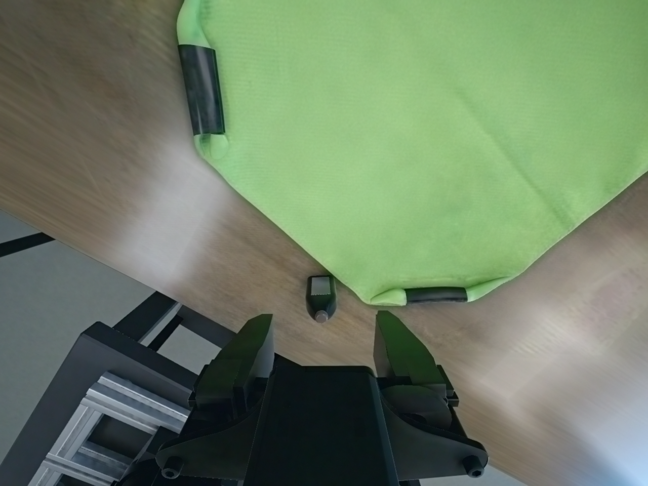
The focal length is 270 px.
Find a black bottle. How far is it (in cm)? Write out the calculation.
Position in the image: (326, 294)
Edge pixels: (305, 298), (336, 297)
Apparent size = sqrt((336 - 305)^2 + (298 - 297)^2) = 31 px
Physical size: about 2.1 cm
Distance = focal length * physical size / apparent size = 270 * 2.1 / 31 = 18.3 cm
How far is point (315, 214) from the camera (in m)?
0.19
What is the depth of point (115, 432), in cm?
27.0
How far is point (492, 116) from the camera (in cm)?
17.4
